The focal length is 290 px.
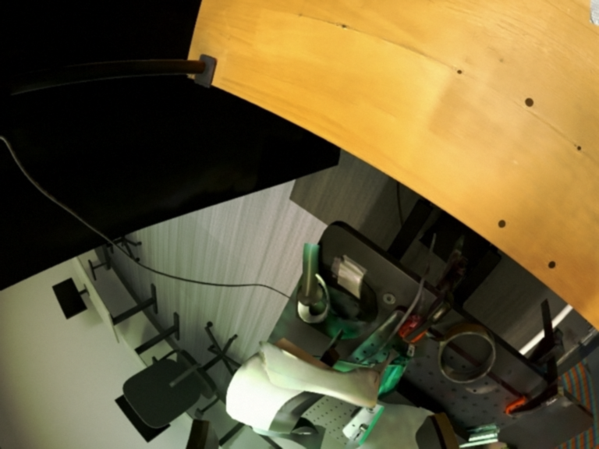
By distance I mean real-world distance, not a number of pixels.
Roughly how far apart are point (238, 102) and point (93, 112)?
0.370 meters

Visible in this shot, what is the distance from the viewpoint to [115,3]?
1.003 feet

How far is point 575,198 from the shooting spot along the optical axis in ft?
0.655

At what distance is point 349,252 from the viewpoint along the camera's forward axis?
0.408m

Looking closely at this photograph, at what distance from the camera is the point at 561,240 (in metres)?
0.220

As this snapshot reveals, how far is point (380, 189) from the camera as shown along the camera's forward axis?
1.232 meters

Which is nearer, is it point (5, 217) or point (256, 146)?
point (5, 217)

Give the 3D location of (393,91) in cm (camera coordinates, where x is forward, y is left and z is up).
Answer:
(28.4, -10.3, 14.6)

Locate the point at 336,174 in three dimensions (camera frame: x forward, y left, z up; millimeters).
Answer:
(1333, -173, 235)

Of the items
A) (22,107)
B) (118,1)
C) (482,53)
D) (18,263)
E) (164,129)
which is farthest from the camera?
(164,129)

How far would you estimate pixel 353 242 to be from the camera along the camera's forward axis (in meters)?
0.398

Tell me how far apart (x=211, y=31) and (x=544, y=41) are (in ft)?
1.550

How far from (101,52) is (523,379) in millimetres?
833

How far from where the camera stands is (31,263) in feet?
1.235

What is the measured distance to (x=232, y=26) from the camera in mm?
372

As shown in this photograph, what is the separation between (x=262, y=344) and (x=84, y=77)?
0.404 m

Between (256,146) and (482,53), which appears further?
(256,146)
